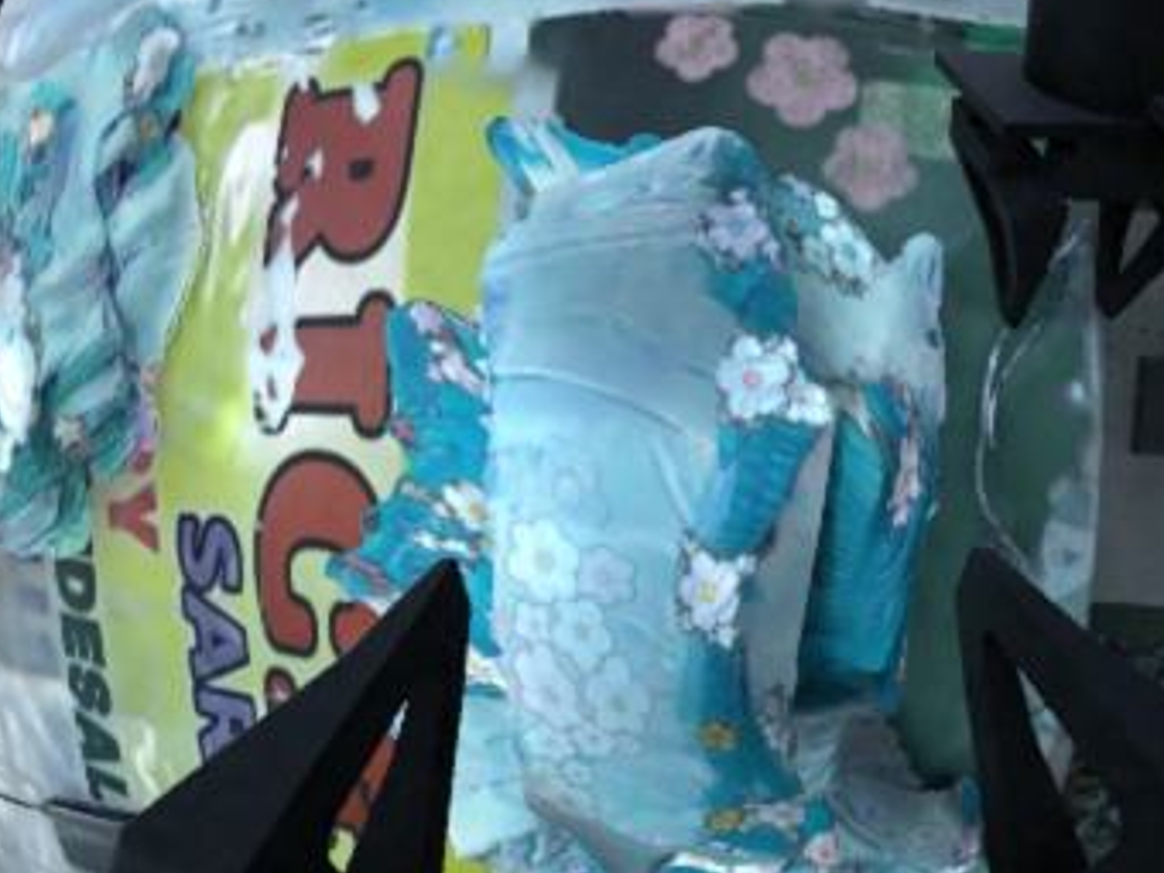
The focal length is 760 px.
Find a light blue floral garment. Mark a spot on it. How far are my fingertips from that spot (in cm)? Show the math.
Where the fingertips would meet: at (714, 577), depth: about 13.1 cm
Light blue floral garment: at (641, 388), depth: about 20.1 cm
Ahead = object depth - fingertip depth = 20.1 - 13.1 = 7.0 cm
Right of the fingertips: about -1.7 cm
Down from the fingertips: about -4.2 cm
Distance = sqrt(ahead^2 + right^2 + down^2) = sqrt(7.0^2 + (-1.7)^2 + (-4.2)^2) = 8.3 cm
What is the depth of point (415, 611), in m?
0.11
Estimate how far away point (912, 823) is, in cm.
34.7
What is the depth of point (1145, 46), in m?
0.17
